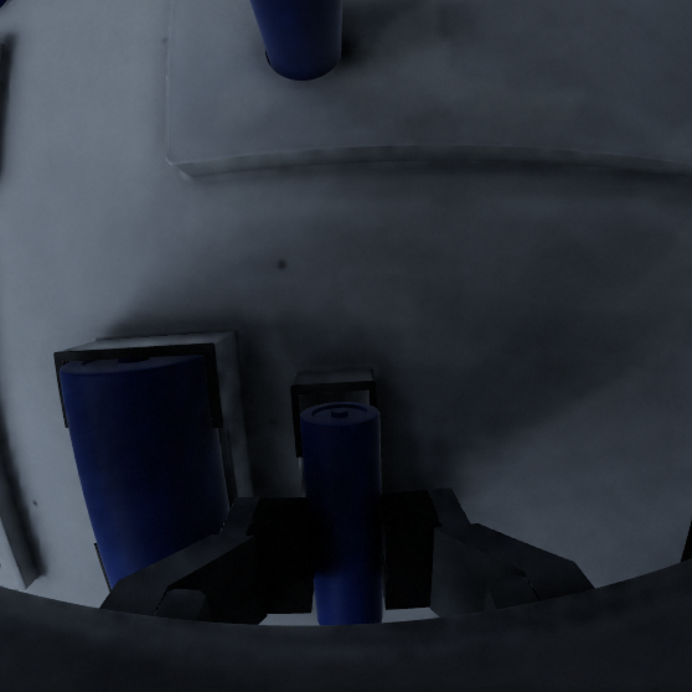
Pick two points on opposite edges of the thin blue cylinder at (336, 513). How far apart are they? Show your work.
Actual size ≈ 1.3 cm
Opposite edges: (310, 514), (379, 512)
Apparent size = √((379 − 310)² + (514 − 512)²) = 69 px
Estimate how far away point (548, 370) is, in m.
0.111
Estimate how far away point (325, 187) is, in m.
0.105
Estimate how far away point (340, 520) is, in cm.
7.9
